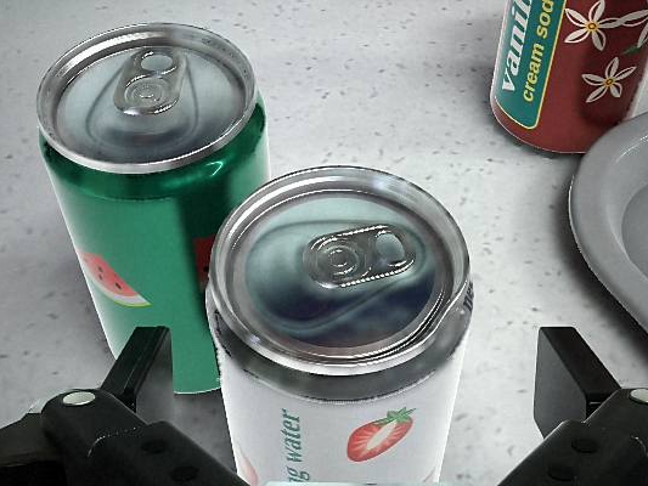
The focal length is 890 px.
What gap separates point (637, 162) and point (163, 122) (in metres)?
0.19

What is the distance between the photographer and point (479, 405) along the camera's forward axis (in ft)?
0.91

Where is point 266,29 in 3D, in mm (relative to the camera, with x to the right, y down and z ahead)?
(-26, -97, 403)

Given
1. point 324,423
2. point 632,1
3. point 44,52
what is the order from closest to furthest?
point 324,423 < point 632,1 < point 44,52

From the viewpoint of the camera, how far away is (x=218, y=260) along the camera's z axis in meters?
0.18

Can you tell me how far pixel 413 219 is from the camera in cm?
19.6

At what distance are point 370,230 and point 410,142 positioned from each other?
17.2 cm

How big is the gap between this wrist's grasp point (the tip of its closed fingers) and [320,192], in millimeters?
37

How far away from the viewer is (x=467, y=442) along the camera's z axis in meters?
0.27

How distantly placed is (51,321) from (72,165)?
10.7cm

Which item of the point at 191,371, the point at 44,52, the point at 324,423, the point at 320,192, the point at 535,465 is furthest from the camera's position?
the point at 44,52

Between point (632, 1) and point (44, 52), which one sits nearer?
point (632, 1)

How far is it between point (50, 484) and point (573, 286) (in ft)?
0.70

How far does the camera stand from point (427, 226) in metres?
0.20

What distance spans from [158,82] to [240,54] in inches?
0.86

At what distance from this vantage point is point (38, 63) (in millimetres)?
389

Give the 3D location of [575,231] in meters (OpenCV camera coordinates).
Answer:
(0.086, -0.004, 0.302)

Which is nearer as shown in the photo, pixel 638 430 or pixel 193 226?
pixel 638 430

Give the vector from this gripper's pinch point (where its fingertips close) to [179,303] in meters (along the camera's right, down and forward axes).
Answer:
(-0.045, -0.009, 0.039)

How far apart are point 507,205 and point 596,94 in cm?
5.1

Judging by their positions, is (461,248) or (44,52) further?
(44,52)

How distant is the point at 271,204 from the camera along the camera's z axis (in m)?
0.20

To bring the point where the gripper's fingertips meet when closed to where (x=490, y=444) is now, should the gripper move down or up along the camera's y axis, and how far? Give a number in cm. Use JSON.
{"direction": "down", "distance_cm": 3.6}

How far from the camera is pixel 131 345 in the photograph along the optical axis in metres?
0.17

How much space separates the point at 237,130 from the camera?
21.0cm

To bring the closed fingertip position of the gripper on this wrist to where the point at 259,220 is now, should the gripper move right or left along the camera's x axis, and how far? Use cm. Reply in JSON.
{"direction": "left", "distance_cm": 2.1}

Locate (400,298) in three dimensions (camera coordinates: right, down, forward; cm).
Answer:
(1.6, 1.1, 18.0)
